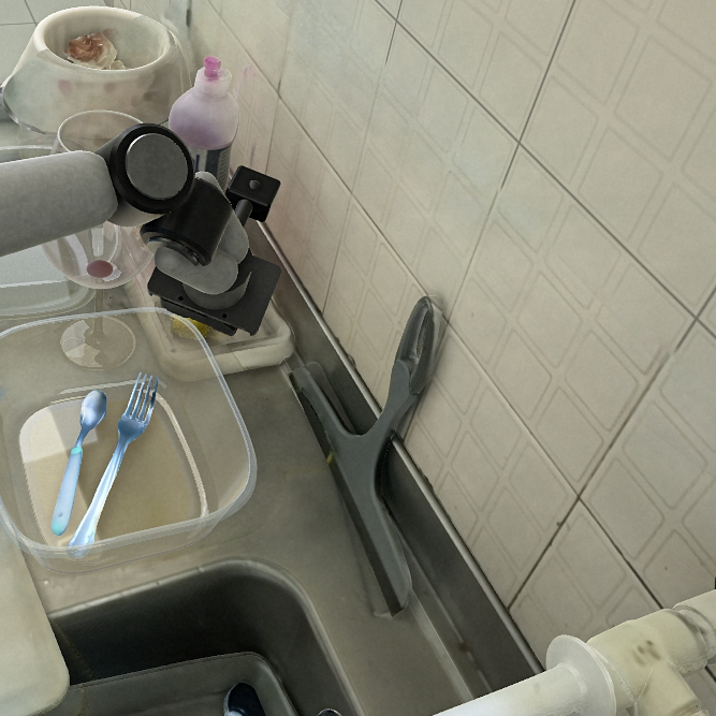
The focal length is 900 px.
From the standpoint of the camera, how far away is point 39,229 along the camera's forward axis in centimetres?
55.8

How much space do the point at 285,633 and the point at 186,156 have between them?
0.406m

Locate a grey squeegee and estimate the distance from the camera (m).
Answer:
(368, 508), 0.770 m

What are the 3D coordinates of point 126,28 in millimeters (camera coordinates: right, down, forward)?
(-267, -380, 999)

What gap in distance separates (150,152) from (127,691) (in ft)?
1.408

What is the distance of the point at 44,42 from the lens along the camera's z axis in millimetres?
920

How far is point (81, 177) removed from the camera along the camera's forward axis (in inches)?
22.41

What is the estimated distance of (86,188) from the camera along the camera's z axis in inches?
22.48

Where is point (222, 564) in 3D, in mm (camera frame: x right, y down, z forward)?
(-109, 165, 730)

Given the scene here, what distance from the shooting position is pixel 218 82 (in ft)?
2.468

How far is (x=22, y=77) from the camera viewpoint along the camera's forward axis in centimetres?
93.7

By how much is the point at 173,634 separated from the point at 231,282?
1.002ft

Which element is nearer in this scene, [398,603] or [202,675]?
[398,603]

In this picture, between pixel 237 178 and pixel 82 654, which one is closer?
pixel 82 654

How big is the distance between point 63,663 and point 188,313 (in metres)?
0.295

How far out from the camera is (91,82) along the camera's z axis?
895 millimetres

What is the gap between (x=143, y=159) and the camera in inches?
23.25
